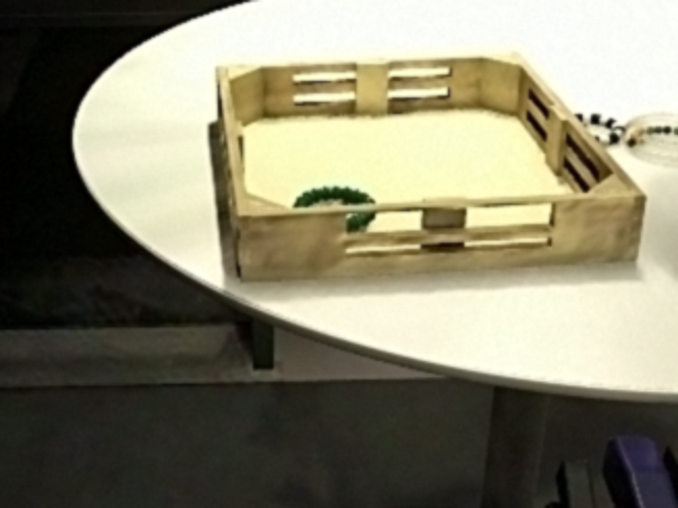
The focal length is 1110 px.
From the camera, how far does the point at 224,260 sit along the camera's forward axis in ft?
2.626

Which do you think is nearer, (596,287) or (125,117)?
(596,287)

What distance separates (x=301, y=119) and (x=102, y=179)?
0.676ft

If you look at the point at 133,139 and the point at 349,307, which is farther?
the point at 133,139

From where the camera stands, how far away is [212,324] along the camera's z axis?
2574 mm

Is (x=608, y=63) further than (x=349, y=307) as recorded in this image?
Yes

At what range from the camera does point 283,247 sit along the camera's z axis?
76.0 centimetres

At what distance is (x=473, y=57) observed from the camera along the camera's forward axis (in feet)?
3.363

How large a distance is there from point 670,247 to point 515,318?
159 millimetres

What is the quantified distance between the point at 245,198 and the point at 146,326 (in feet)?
6.045

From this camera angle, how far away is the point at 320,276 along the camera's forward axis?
2.545ft

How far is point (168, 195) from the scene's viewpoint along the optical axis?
888mm

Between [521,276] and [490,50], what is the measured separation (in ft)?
1.562

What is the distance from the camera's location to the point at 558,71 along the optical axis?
1147 millimetres

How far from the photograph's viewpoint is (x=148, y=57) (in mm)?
1177

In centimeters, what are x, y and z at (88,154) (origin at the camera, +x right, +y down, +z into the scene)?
(-22.0, -8.7, 95.6)

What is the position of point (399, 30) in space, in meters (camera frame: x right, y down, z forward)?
(0.069, -0.256, 1.262)

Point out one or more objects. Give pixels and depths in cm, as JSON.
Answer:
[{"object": "wooden tray", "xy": [469, 162], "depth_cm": 94.4}, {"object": "clear ring toy", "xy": [658, 125], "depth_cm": 98.4}]
